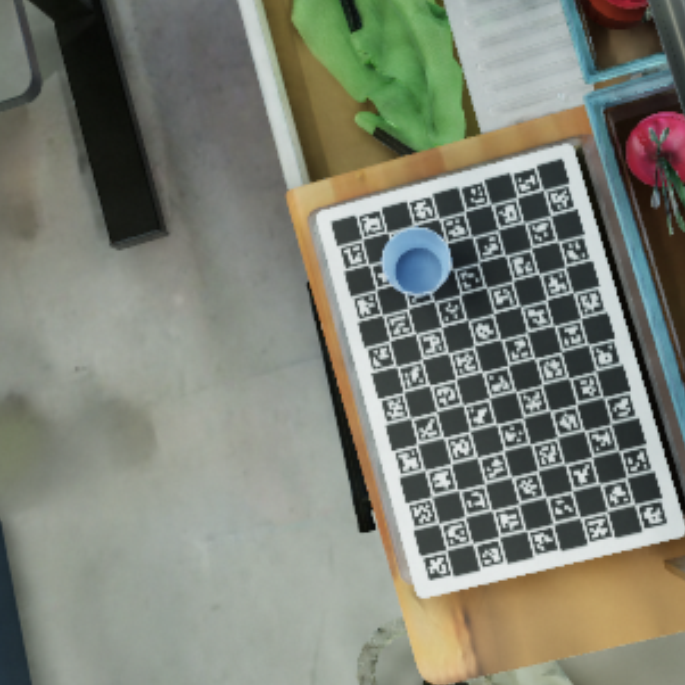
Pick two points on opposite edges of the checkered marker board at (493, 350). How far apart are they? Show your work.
True size ≈ 29.8 cm
Edges: (446, 177), (552, 566)
Size in pixels = sqrt((552 - 446)^2 + (566 - 177)^2) = 403 px
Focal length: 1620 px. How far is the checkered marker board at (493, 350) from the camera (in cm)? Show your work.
Distance from the camera = focal length * true size / size in pixels = 1620 * 29.8 / 403 = 119.8 cm
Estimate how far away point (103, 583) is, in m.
1.88
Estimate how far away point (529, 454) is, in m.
1.20
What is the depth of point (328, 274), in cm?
127.3
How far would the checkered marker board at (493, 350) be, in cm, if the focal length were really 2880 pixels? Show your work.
Distance from the camera = focal length * true size / size in pixels = 2880 * 29.8 / 403 = 213.0 cm
